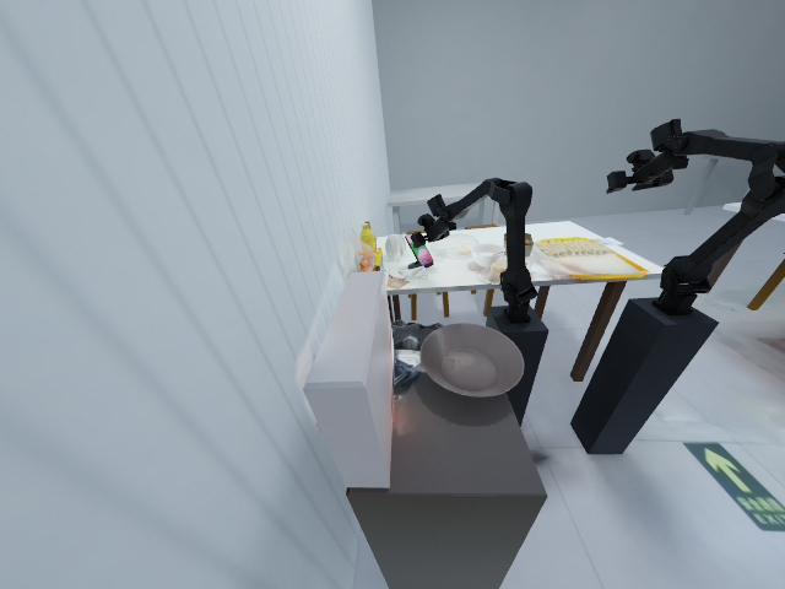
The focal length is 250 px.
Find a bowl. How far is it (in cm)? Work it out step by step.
Location: (482, 374)
Edges: (421, 360), (523, 360)
Span in pixels = 523 - 421 = 102 px
Actual span ≈ 23.6 cm
Distance = focal length · actual span / span in pixels = 250 · 23.6 / 102 = 57.8 cm
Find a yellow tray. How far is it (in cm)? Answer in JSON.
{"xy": [572, 266], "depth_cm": 104.2}
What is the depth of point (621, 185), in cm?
83.8
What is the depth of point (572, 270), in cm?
101.6
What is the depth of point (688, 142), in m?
0.67
